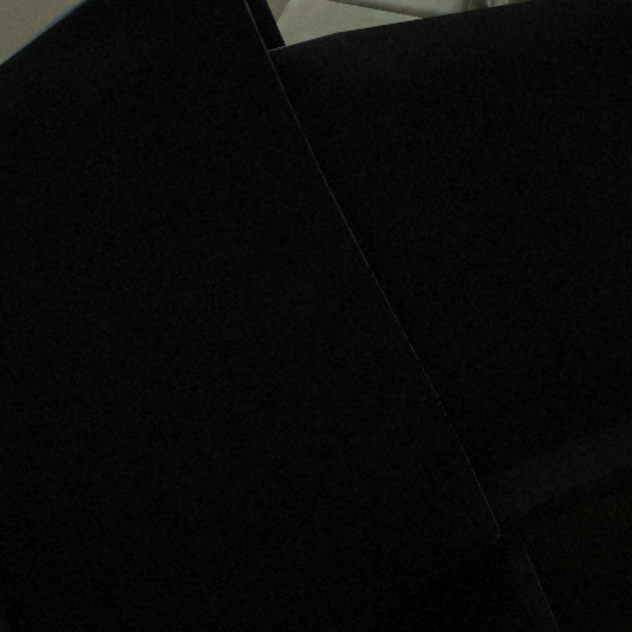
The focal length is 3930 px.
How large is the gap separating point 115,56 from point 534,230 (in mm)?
43

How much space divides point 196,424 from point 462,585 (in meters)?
0.03

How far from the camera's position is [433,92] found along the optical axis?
14.92 inches

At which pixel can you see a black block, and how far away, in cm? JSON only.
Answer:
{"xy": [365, 363], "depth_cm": 36.1}

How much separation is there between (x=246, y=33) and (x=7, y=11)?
0.11m

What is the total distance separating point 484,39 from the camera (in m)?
0.38

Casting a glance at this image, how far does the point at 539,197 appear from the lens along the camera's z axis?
37.4 cm

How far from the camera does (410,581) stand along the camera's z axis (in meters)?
0.35

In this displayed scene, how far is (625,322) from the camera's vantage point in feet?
1.21

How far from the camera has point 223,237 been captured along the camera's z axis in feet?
1.20

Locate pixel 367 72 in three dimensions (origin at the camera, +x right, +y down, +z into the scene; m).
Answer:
(0.005, -0.024, 0.379)

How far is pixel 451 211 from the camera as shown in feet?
1.22

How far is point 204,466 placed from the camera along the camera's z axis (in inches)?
13.94

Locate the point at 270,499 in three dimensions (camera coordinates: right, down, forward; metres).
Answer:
(-0.004, 0.016, 0.353)
